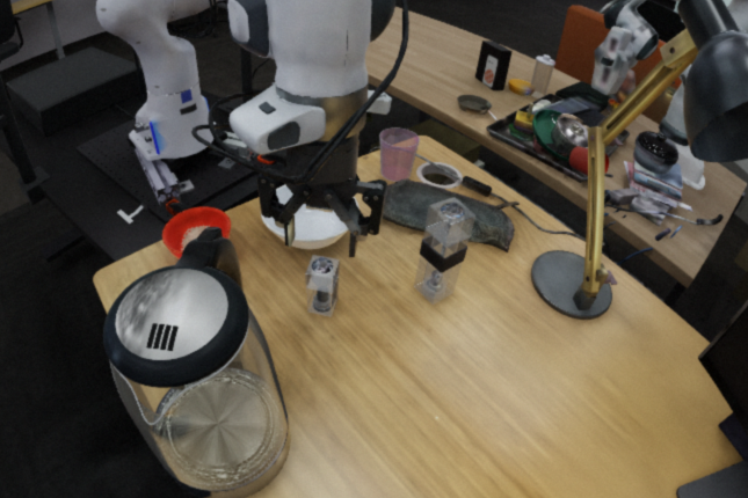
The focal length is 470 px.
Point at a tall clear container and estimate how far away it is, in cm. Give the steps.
Location: (440, 271)
Opposite edges: (420, 245), (464, 256)
Apparent size = √((464 − 420)² + (256 − 245)²) = 45 px
Actual size ≈ 6.2 cm
Depth = focal length × actual size ÷ apparent size = 470 × 6.2 ÷ 45 = 64.8 cm
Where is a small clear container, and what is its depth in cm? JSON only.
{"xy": [318, 302], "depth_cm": 63.3}
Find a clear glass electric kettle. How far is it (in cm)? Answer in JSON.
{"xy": [187, 317], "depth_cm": 33.3}
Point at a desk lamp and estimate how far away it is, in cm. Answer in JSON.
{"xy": [728, 78], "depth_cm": 25.3}
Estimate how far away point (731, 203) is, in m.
1.07
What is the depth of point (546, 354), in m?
0.61
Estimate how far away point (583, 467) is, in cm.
49.4
